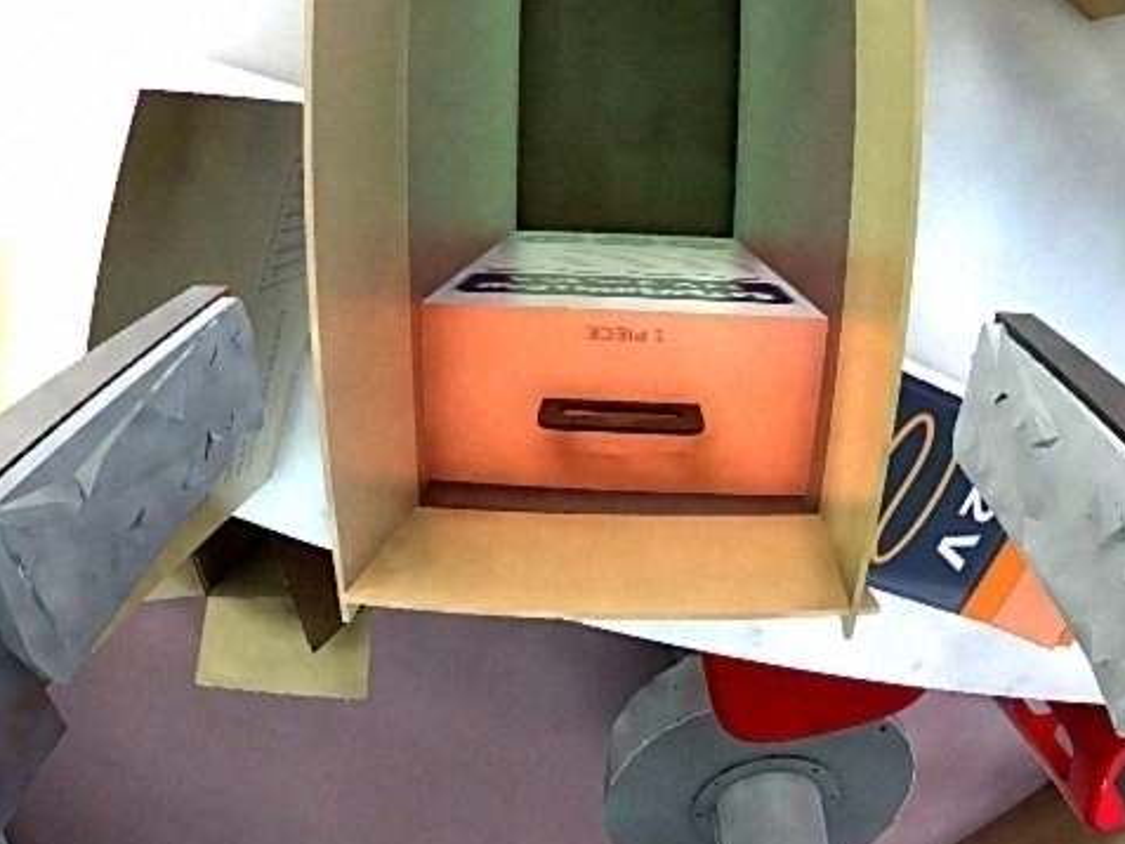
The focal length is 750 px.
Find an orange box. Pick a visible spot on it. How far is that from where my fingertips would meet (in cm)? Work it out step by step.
Where the fingertips would meet: at (608, 379), depth ≈ 7.0 cm
Orange box: at (553, 354), depth ≈ 19.9 cm
Ahead = object depth − fingertip depth = 19.9 − 7.0 = 12.9 cm
Right of the fingertips ≈ -0.7 cm
Down from the fingertips ≈ 0.2 cm
Total distance = √(ahead² + right² + down²) = √(12.9² + (-0.7)² + 0.2²) = 12.9 cm
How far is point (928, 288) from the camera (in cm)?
36.6
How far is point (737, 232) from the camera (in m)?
0.35
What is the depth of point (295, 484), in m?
0.42
